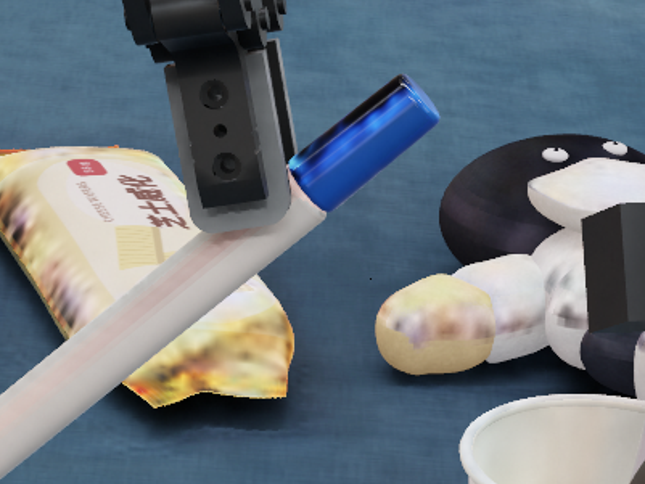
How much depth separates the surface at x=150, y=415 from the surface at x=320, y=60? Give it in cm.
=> That's about 30.8 cm.
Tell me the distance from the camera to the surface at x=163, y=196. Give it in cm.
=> About 114.7 cm from the camera.
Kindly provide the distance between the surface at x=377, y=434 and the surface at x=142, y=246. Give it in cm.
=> ~10.5 cm
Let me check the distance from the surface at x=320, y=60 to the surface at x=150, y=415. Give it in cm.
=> roughly 33.7 cm
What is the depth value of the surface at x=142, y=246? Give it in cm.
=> Roughly 110.7 cm.
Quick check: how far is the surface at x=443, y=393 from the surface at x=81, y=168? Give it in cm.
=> That's roughly 15.8 cm.
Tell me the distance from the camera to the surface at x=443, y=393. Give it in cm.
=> Estimated at 109.4 cm.
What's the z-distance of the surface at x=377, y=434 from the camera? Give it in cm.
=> The camera is 106.3 cm from the surface at x=377, y=434.
